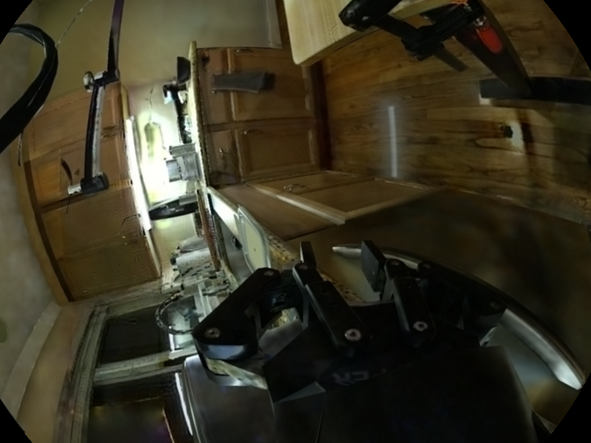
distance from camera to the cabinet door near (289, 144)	145.3cm
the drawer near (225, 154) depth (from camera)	127.0cm
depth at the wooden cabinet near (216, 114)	117.9cm
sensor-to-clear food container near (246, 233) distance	56.3cm
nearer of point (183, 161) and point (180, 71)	Point (180, 71)
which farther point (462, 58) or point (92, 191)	Point (462, 58)
